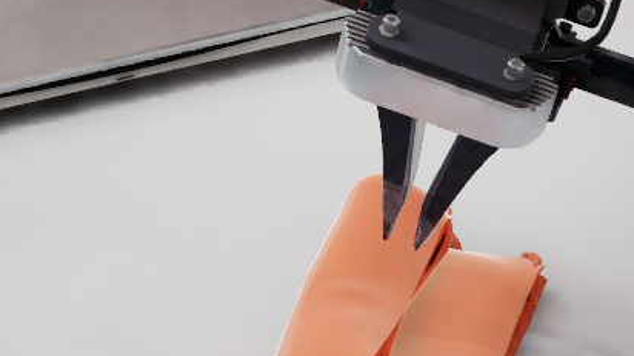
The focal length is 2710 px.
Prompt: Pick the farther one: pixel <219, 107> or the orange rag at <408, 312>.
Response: Pixel <219, 107>.

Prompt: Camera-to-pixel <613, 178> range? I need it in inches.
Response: 46.4 in.

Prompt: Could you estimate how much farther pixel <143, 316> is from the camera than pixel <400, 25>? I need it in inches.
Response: 5.7 in.

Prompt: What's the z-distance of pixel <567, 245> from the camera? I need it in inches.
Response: 44.3 in.

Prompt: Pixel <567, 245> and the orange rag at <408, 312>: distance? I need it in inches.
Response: 3.9 in.

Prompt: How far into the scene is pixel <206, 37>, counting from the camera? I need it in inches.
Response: 49.2 in.

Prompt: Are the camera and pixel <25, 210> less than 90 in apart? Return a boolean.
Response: True

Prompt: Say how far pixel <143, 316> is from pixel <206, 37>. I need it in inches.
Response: 8.3 in.

